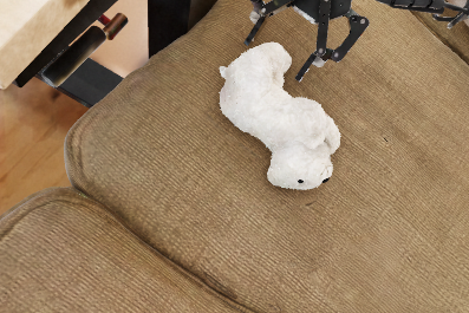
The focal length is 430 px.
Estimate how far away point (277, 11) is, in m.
0.512
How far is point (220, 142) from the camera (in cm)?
50.4
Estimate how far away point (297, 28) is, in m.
0.585
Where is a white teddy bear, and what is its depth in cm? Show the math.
Pixel: (298, 128)
Endpoints: (237, 57), (322, 183)
Span in the image = √((322 - 237)² + (183 - 57)²) = 152 px
Physical span ≈ 16.6 cm
Distance = focal length · physical span / span in the image = 430 · 16.6 / 152 = 47.0 cm
